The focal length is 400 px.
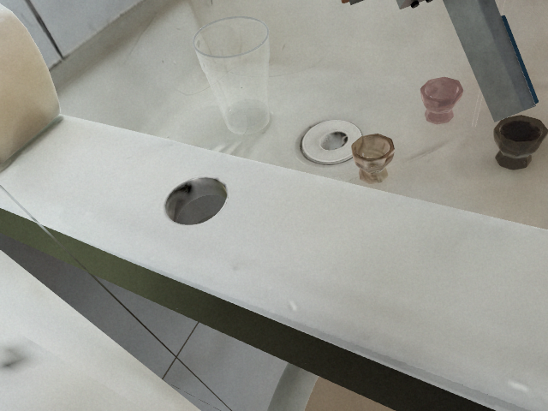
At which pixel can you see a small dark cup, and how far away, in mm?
(511,138), 305 mm

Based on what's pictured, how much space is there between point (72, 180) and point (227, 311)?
12.3cm

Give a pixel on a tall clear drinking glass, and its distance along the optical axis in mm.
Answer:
[243, 93], 375 mm

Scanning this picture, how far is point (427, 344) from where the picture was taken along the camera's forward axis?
0.454 feet

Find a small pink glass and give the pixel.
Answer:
(440, 110)

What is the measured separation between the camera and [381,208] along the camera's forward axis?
0.191m

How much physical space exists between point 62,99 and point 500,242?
379 millimetres

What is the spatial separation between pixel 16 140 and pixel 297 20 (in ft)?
1.078

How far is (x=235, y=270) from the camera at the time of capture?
17.4 centimetres

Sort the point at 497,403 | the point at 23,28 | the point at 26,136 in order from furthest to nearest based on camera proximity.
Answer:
the point at 26,136 > the point at 23,28 > the point at 497,403

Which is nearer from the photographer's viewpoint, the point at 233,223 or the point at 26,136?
the point at 233,223

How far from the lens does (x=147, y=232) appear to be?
0.200 m

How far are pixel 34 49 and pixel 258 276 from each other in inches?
8.20

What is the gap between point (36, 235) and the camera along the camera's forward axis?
284mm

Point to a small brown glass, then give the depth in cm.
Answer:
(366, 148), 34.9 cm

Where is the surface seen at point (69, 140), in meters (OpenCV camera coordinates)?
(-0.137, -0.043, 0.270)

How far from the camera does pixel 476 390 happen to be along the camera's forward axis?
12.6 centimetres

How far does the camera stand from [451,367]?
132mm

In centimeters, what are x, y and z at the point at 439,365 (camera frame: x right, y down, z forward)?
(5.5, 5.3, 13.3)

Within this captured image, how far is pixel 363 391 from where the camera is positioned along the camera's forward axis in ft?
0.581

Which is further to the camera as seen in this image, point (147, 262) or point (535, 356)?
point (147, 262)
